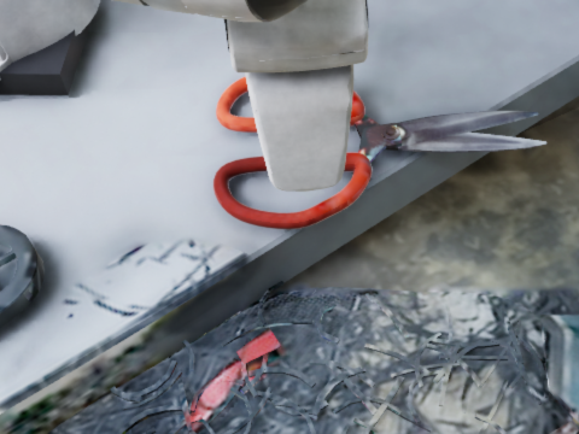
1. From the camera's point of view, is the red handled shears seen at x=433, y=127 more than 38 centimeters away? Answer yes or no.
yes
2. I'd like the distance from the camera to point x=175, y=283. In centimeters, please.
Around 48.5 centimeters.
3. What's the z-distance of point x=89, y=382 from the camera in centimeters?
I'd say 47.6 centimeters.
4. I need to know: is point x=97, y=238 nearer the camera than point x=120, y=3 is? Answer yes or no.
yes
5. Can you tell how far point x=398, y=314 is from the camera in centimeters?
51.9 centimeters or so.
